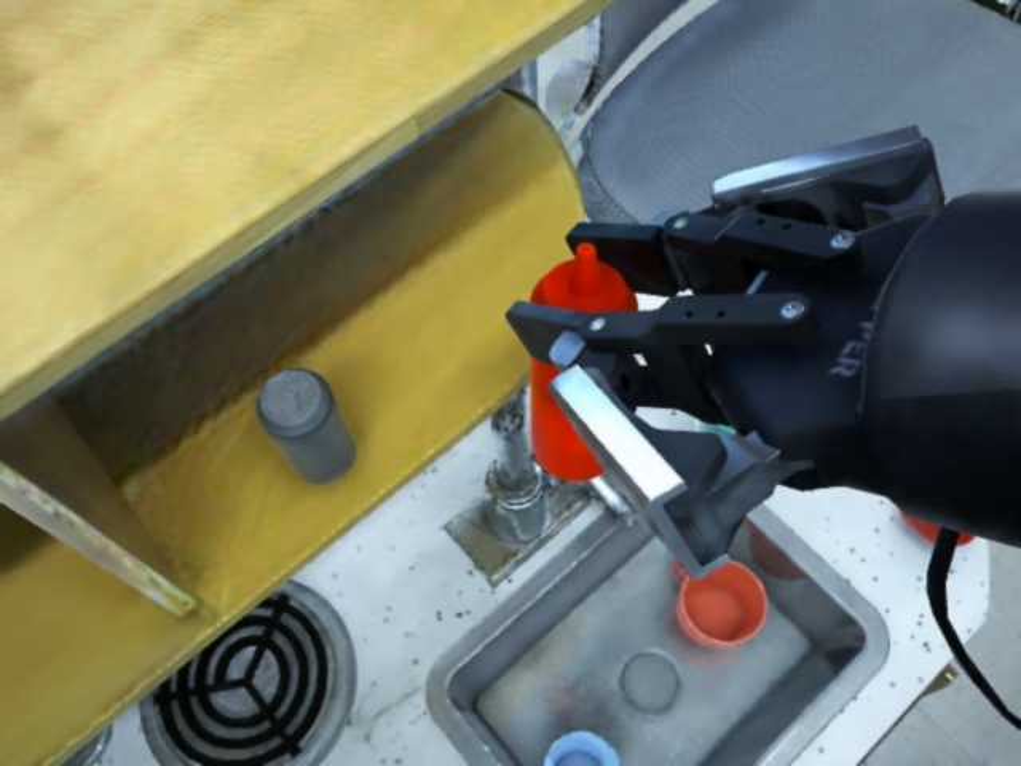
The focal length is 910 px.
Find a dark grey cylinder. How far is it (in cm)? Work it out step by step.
Location: (326, 442)
Edges: (274, 443), (340, 410)
Size in pixels = sqrt((340 - 274)^2 + (443 - 410)^2) = 74 px
Physical size: about 2.7 cm
Depth = focal length * physical size / size in pixels = 910 * 2.7 / 74 = 33.2 cm
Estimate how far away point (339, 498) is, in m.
0.37
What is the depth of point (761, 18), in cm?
95.7
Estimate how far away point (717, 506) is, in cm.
20.2
